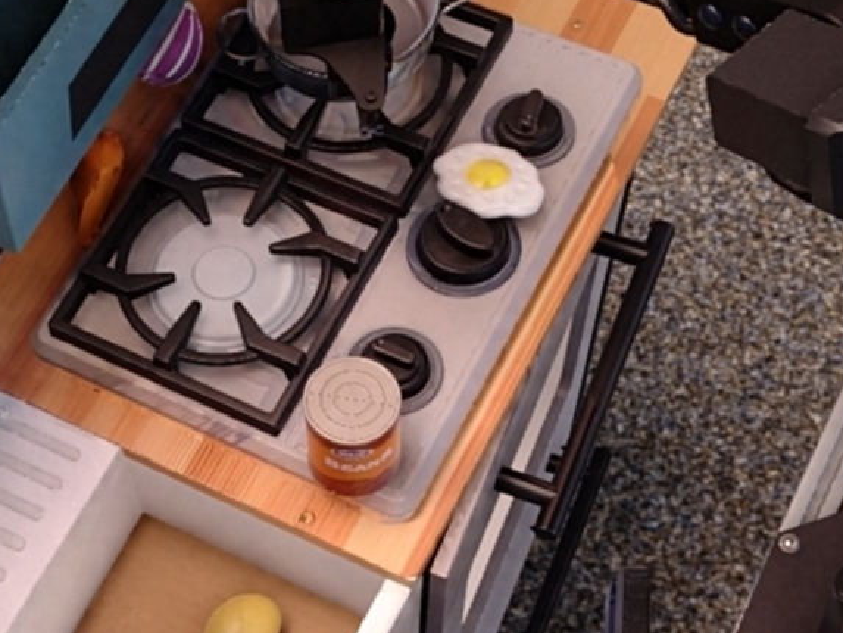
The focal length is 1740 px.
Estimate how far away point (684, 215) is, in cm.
150.9
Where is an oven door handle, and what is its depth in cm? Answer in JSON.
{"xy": [511, 499], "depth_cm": 115.7}
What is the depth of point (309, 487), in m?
0.855
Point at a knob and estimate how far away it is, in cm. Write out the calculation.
Location: (470, 252)
Edges: (417, 232), (508, 261)
Apparent span = √((508 - 417)² + (261 - 232)²) = 96 px
Real span ≈ 4.8 cm
Distance = focal length · real span / apparent span = 1740 · 4.8 / 96 = 87.0 cm
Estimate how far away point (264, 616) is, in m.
0.888
